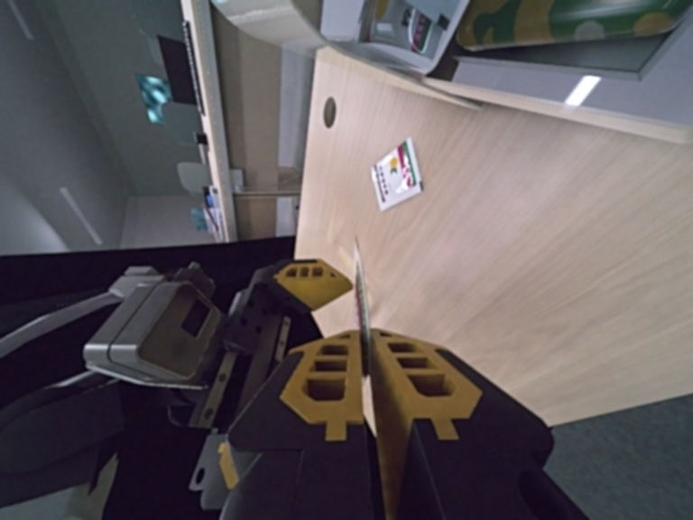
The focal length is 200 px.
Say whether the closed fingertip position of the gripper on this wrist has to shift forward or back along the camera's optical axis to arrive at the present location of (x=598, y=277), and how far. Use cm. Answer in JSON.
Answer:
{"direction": "forward", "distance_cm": 5.1}

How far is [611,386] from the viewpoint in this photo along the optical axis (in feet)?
0.521

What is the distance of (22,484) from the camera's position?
0.128 m

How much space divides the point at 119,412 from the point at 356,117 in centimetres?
42.9

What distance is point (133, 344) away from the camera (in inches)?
3.37

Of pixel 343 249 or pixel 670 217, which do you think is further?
pixel 343 249

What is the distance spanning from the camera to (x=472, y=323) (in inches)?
9.46

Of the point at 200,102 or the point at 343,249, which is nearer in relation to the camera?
the point at 343,249

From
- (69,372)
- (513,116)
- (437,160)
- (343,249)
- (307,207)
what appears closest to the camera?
(513,116)

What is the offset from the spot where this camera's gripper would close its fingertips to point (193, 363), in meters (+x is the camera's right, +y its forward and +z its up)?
(-0.093, 0.011, -0.017)

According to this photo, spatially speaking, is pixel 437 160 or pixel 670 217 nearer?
pixel 670 217

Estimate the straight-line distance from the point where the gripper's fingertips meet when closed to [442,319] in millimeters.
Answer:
211

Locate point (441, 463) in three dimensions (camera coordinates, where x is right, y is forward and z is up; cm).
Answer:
(1.6, 3.3, -3.3)

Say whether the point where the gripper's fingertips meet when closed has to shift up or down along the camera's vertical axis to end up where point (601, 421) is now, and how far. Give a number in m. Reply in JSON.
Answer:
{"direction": "down", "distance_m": 0.463}

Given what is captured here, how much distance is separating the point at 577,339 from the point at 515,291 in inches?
2.10

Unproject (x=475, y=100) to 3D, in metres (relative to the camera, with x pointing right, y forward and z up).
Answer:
(0.111, 0.176, 0.137)

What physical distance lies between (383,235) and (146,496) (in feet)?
4.592

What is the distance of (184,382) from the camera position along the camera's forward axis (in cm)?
13.0

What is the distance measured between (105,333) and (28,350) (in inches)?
73.10

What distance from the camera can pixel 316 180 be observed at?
1.600ft

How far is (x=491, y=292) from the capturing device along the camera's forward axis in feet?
0.711

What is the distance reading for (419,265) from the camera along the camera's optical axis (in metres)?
0.288

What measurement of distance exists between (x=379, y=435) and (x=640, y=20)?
201 mm

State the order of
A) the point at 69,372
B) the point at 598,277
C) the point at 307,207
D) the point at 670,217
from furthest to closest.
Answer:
the point at 69,372, the point at 307,207, the point at 598,277, the point at 670,217

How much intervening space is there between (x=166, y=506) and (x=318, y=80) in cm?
154.6

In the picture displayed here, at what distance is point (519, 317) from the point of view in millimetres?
200

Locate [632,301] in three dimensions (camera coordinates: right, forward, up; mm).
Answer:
(199, 143, -29)
